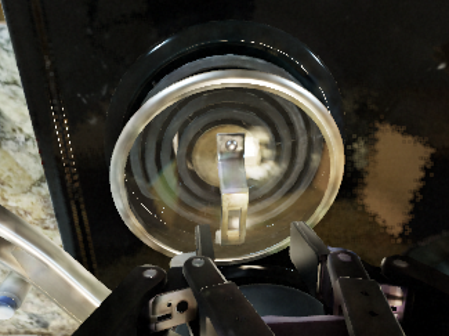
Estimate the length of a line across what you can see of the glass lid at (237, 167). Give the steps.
Actual span: about 17.1 cm
Endpoints: (110, 167), (343, 167)
Apparent span = 343 - 110 = 233 px
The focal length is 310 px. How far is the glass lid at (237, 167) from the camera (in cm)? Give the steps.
Distance = focal length * actual span / apparent span = 310 * 17.1 / 233 = 22.8 cm
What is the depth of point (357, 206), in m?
0.273
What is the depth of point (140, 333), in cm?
11.4
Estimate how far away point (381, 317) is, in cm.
8.1
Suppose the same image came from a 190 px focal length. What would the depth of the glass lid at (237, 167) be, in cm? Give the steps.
Distance = focal length * actual span / apparent span = 190 * 17.1 / 233 = 13.9 cm
